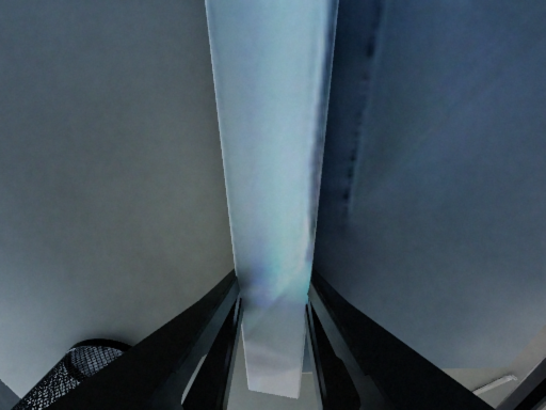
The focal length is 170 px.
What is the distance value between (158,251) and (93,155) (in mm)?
71

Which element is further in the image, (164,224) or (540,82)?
(164,224)

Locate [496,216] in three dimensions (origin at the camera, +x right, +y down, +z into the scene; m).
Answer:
(0.107, 0.005, 0.081)

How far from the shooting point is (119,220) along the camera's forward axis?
0.377 feet

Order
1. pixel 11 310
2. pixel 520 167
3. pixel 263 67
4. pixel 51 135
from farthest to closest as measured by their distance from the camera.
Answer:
pixel 11 310 > pixel 51 135 > pixel 520 167 > pixel 263 67

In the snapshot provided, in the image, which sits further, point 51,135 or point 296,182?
point 51,135

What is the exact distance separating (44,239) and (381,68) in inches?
8.72

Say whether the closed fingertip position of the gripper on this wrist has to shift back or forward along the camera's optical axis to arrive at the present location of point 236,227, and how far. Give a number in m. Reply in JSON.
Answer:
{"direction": "back", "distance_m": 0.023}

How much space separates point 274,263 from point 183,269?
91 millimetres

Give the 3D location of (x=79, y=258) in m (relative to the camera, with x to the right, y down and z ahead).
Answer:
(-0.144, 0.040, 0.126)

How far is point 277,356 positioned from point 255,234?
0.279 ft

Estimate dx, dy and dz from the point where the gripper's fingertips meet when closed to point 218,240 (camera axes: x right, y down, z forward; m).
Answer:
(-0.039, -0.015, 0.026)

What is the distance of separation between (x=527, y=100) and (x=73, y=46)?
19.5 centimetres

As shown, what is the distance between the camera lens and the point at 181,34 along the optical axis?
80mm

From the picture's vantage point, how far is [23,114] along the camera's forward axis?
0.301 ft

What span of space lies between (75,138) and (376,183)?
16.2 centimetres

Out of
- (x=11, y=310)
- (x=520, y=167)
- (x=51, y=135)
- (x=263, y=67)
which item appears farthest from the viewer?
(x=11, y=310)

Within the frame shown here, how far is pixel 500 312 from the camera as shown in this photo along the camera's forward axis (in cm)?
10.5

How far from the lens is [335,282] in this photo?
97mm

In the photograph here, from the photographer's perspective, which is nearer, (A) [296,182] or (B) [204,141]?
(A) [296,182]

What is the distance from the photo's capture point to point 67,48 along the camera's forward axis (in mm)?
82

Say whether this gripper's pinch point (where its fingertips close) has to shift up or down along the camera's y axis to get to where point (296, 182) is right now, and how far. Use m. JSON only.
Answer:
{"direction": "up", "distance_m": 0.049}

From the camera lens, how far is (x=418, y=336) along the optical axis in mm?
114

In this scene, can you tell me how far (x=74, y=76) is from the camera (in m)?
0.086

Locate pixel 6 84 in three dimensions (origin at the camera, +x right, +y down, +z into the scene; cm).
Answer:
(-13.6, -6.1, 8.7)

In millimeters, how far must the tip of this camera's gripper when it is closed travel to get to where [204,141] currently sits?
87

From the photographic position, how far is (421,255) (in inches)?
3.53
